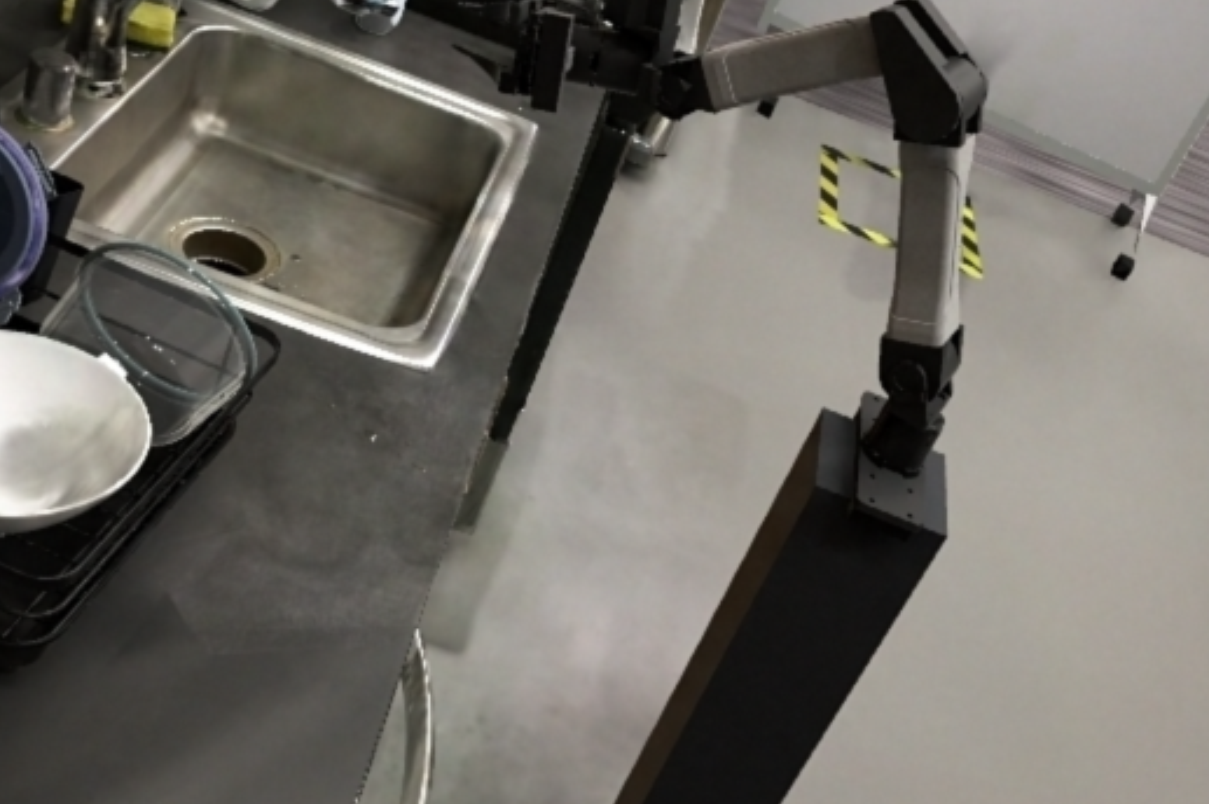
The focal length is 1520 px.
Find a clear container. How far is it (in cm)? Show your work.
Location: (178, 365)
Edge pixels: (115, 371), (206, 278)
Size in the image = √((206 - 115)² + (371 - 278)²) = 130 px
Actual size ≈ 8.7 cm
Distance = focal length × actual size / size in the image = 1520 × 8.7 / 130 = 101.7 cm
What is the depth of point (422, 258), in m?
1.735
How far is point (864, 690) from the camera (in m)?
2.537
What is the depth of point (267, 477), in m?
1.172
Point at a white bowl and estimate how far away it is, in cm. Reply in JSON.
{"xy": [29, 424], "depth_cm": 102.0}
